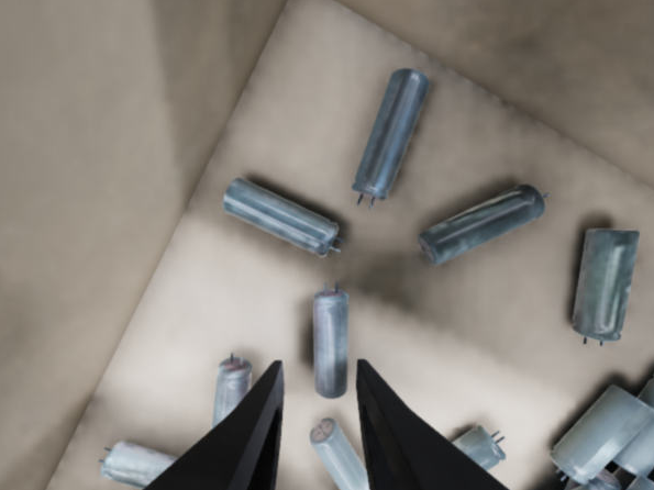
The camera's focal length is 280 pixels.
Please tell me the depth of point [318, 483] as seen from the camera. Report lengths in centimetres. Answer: 12.3
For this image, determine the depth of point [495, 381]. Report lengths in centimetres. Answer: 12.0
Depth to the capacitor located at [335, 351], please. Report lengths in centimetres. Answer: 10.2
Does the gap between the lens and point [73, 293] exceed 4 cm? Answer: yep
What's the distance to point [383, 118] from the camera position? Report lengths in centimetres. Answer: 9.6
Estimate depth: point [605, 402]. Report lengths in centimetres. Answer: 11.5
